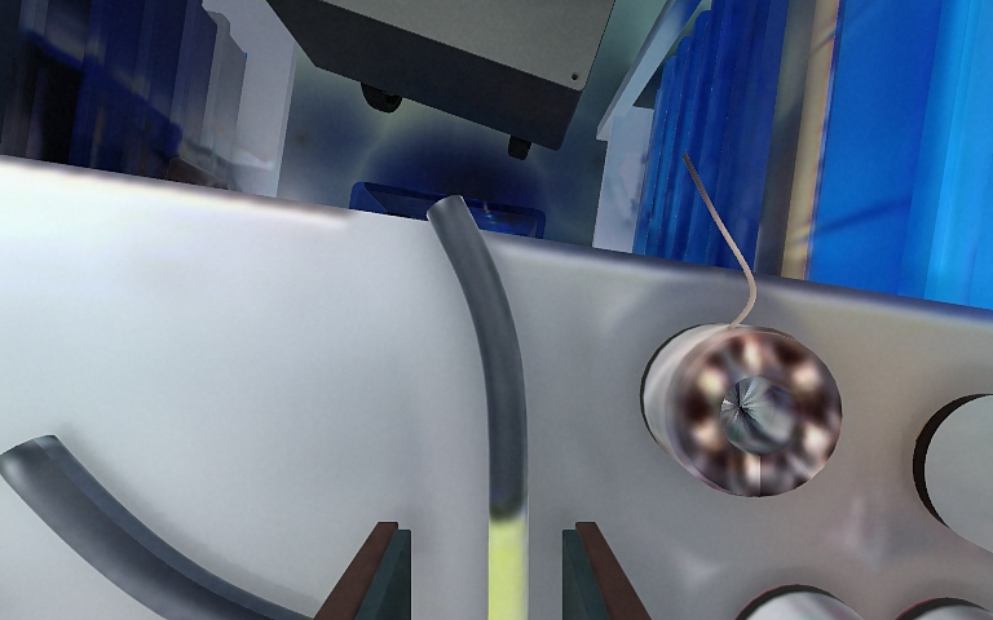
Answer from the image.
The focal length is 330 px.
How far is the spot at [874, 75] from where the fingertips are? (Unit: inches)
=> 12.4 in
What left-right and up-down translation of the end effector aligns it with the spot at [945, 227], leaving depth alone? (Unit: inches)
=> right 7.4 in and up 3.5 in
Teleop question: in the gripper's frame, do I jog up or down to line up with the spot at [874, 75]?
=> up
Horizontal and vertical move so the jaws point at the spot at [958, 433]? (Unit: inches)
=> right 4.1 in and up 1.1 in
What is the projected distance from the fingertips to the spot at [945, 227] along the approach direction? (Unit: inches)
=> 2.8 in
